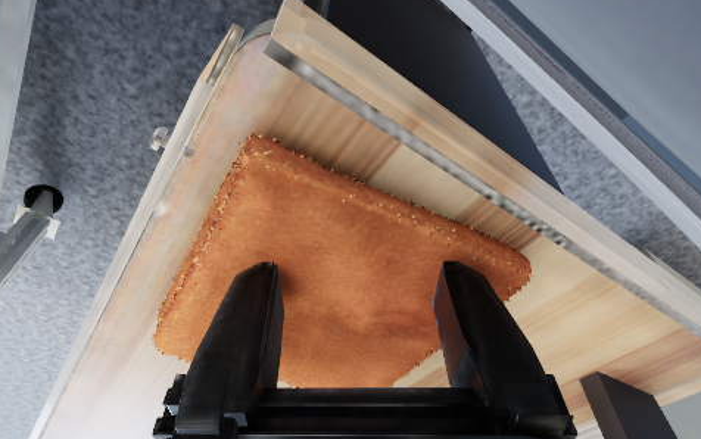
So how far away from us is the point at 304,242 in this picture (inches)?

The depth is 4.9 inches.

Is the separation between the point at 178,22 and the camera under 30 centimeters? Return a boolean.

False

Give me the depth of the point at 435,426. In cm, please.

Close to 9.8 centimeters.

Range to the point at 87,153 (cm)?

It's about 72.4 centimeters away.

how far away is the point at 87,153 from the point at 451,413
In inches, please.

About 31.8 inches apart.

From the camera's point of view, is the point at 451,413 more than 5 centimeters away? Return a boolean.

True

